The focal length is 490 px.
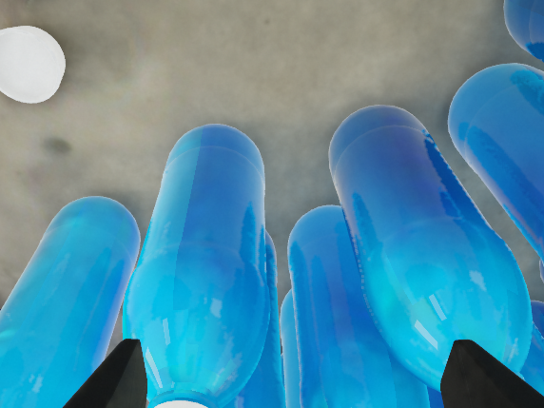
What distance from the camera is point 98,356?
0.31 metres

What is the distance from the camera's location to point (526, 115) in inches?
11.58

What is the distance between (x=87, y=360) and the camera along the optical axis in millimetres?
292

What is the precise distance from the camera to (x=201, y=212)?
27.1 cm

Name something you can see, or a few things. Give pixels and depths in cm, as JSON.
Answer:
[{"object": "small white disc", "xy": [14, 65], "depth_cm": 34.6}, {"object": "unlabelled blue bottle", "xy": [201, 251], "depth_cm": 24.1}]

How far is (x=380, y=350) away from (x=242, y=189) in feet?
0.41

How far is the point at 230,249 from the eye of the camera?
0.25m

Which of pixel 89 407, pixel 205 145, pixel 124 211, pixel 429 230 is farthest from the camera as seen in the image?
pixel 124 211

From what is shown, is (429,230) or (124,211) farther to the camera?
(124,211)

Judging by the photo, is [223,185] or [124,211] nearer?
[223,185]

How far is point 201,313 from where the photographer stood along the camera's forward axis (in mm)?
217

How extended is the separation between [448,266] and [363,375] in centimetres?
9.1

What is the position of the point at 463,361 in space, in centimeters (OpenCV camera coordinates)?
(3.3, 2.8, 8.8)

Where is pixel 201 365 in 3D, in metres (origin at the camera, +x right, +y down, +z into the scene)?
(-0.030, 0.069, 0.209)

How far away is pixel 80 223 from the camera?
374 mm

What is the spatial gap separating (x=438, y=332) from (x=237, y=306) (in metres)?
0.09

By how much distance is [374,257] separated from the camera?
0.819 ft

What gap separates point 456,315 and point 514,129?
0.456 ft
